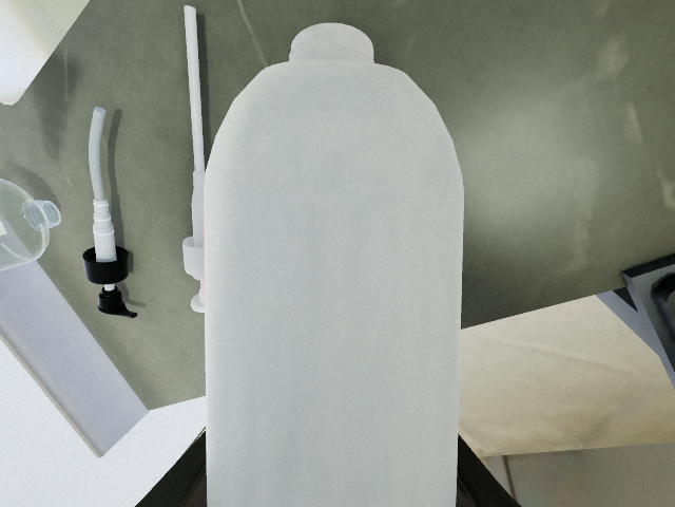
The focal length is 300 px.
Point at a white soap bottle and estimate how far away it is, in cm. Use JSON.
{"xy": [374, 343], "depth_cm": 3.8}
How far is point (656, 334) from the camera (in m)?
0.159
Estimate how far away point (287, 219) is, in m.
0.038
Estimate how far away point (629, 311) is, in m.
0.251
